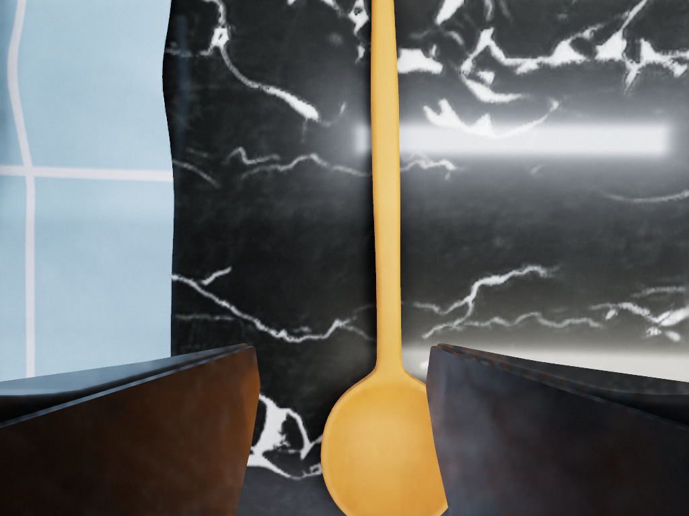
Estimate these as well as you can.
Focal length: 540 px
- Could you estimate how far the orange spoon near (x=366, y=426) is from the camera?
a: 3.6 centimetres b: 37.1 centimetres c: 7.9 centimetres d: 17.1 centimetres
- d
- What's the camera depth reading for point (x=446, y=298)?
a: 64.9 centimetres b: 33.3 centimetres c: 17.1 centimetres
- c
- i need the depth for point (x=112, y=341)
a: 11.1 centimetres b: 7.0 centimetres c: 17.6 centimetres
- c
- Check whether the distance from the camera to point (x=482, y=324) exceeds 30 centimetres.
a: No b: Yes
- a
